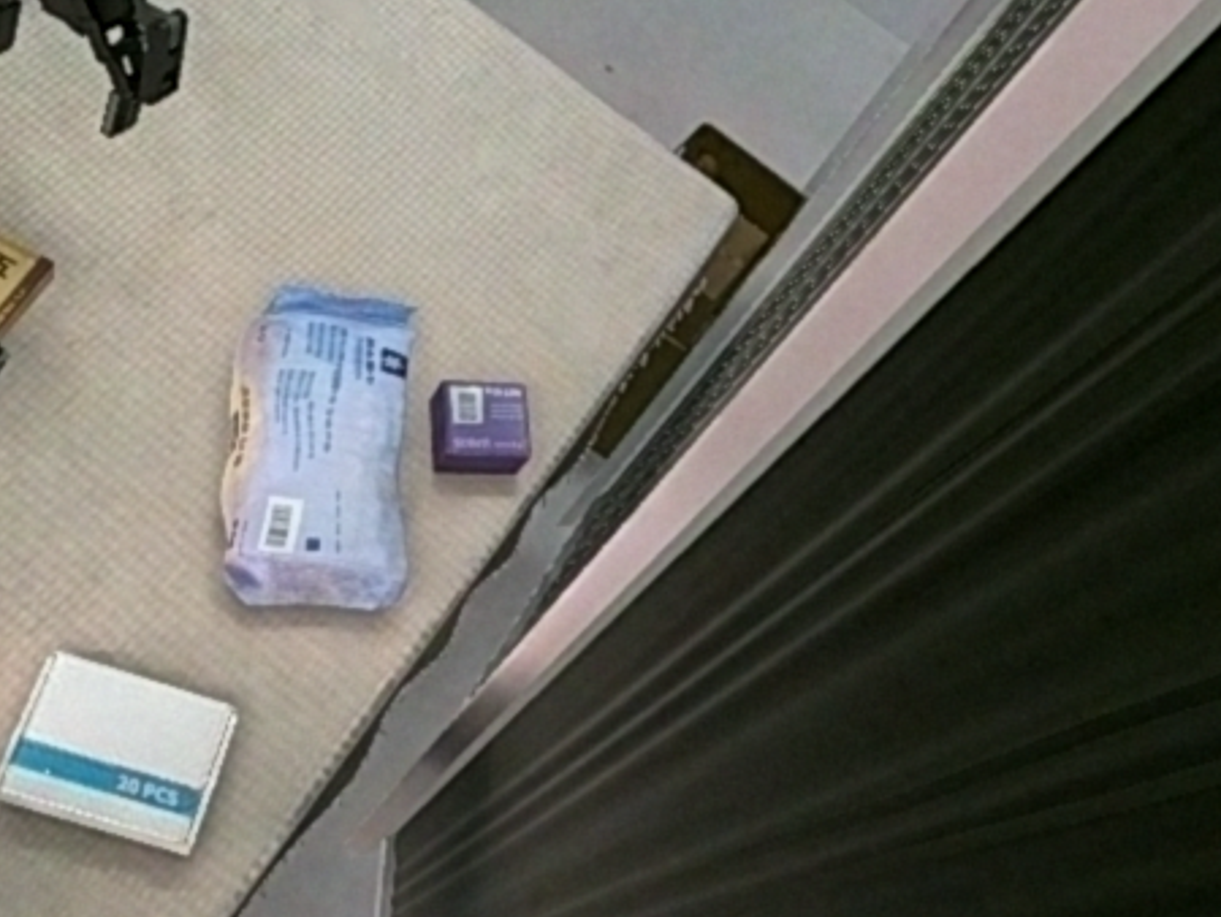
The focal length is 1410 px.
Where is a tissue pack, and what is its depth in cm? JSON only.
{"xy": [337, 519], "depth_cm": 100.5}
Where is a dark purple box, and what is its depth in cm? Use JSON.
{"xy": [476, 427], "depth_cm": 109.4}
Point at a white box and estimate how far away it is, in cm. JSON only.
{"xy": [77, 709], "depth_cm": 91.6}
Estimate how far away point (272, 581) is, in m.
0.997
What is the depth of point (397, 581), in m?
1.006
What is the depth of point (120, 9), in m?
0.839
